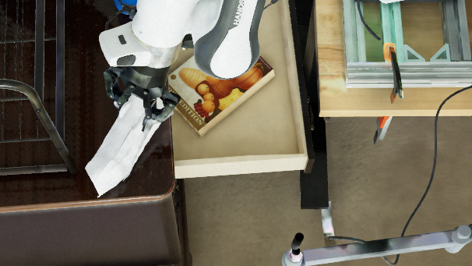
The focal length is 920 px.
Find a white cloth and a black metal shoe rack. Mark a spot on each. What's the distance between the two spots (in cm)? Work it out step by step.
White cloth: pixel (126, 130), depth ≈ 161.2 cm
Black metal shoe rack: pixel (62, 150), depth ≈ 155.3 cm
Offset across the image ≈ 10.9 cm
Depth offset = 161.2 - 155.3 = 5.9 cm
Distance = √(offset across the image² + depth offset²) = √(10.9² + 5.9²) = 12.4 cm
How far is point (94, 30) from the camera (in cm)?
178.6
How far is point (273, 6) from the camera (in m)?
1.921
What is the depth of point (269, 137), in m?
1.811
